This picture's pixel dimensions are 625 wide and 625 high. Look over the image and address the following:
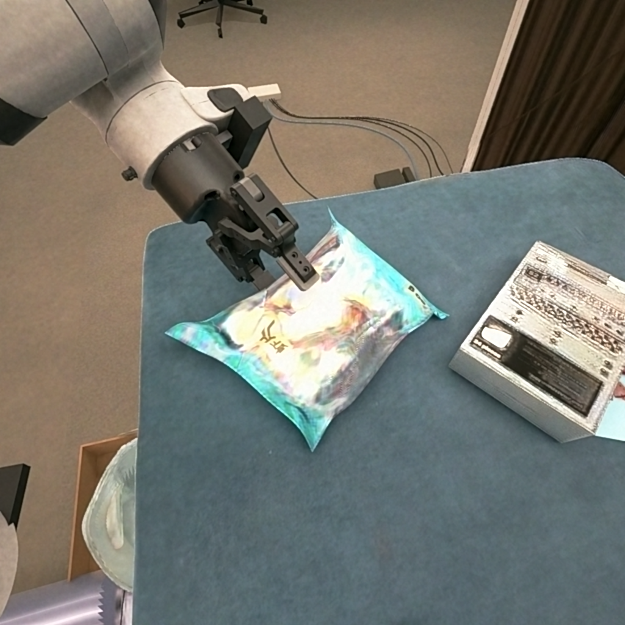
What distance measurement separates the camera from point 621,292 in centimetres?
39.9

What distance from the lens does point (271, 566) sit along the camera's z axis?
30.6cm

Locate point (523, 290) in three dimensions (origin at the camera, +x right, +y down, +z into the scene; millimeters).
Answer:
(214, -23, 400)

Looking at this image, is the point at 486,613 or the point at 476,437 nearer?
the point at 486,613

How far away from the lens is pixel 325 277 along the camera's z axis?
399 mm

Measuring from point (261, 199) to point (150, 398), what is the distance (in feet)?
0.73

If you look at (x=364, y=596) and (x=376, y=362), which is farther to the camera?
(x=376, y=362)

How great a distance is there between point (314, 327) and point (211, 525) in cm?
18.9

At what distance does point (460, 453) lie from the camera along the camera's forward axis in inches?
13.90

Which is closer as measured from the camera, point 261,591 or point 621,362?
point 261,591

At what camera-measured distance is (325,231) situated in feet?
1.72

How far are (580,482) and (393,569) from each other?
17.7 centimetres

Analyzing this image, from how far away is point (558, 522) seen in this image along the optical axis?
32.0 centimetres

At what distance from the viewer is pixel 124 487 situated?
23.64 inches

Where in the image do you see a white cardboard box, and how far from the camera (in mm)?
(533,338), 365 mm

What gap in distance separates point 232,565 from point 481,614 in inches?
7.36

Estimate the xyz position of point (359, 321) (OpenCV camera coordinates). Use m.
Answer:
(0.045, 0.009, 0.383)

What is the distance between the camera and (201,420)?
0.38m
